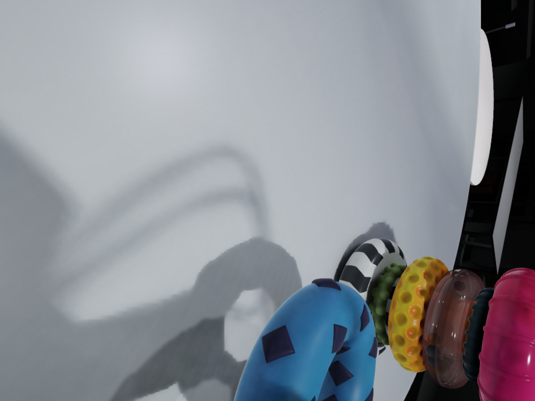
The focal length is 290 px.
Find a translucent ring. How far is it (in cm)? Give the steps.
Position in the image: (447, 317)
Edges: (440, 385), (461, 268)
Size in the image = √((461 − 440)² + (385 − 268)²) = 119 px
Real size ≈ 7.9 cm
Depth = focal length × real size / size in the image = 290 × 7.9 / 119 = 19.3 cm
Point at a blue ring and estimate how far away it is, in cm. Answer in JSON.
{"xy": [279, 377], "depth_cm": 9.1}
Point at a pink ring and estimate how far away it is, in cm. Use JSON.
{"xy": [499, 386], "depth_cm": 15.8}
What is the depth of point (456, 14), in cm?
42.6
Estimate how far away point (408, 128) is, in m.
0.33
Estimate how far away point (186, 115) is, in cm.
13.6
